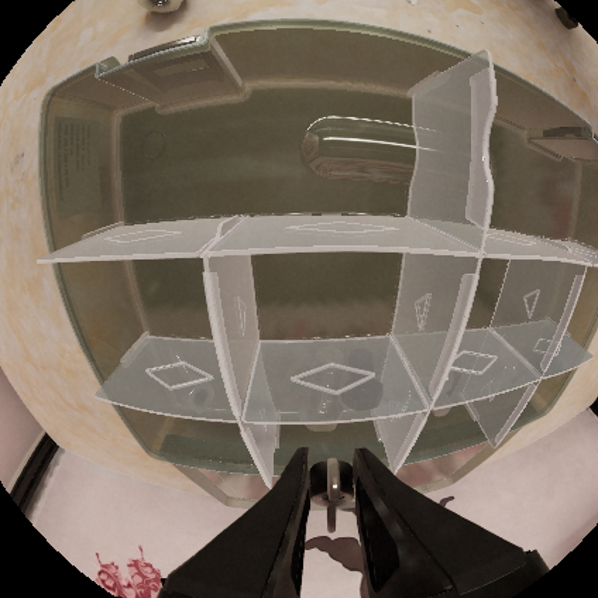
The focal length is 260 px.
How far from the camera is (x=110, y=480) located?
0.296 m

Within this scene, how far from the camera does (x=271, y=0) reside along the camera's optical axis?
0.059 metres

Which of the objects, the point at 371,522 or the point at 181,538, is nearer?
the point at 371,522

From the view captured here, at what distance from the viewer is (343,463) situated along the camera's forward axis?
0.302ft

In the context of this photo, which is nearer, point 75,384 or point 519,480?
point 75,384

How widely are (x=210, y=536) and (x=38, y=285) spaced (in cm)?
38.1

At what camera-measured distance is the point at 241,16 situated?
0.209 feet

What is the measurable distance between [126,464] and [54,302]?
251 millimetres

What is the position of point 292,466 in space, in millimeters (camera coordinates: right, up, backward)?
(-3, -59, -78)

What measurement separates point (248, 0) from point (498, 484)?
2.010 feet

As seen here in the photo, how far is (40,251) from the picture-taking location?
11.4cm

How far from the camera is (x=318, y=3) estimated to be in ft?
0.198

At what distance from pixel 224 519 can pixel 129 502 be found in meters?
0.177

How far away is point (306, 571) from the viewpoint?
20.3 centimetres

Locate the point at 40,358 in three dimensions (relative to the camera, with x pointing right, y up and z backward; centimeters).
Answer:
(-26.6, -6.6, -16.2)

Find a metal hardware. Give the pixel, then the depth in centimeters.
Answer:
(333,477), 6.9 centimeters

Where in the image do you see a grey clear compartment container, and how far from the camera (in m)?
[326,164], 0.093 m

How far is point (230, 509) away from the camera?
0.289m

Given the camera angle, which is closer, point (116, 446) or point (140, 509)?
point (116, 446)
